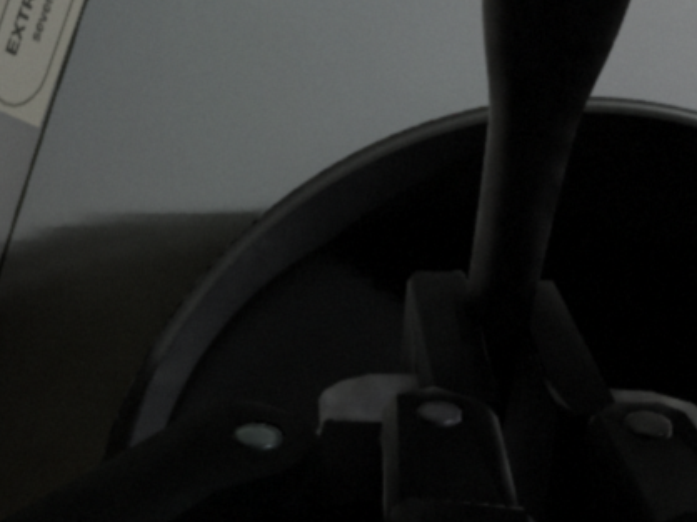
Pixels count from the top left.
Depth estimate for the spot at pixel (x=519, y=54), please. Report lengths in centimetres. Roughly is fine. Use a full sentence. The spot at pixel (x=519, y=54) has a depth from the camera of 13 centimetres.
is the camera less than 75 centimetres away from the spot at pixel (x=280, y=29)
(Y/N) Y
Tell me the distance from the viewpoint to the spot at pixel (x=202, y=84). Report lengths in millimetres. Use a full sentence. The depth of the spot at pixel (x=202, y=84) is 347 millimetres.
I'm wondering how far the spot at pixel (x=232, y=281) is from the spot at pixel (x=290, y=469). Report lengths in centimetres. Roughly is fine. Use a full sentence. Going straight from the spot at pixel (x=290, y=469) to the spot at pixel (x=232, y=281) covers 14 centimetres.
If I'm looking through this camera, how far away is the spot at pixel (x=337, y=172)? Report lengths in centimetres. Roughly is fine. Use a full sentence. Looking through the camera, the spot at pixel (x=337, y=172) is about 23 centimetres away.
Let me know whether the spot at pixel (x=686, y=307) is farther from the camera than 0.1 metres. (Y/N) Y
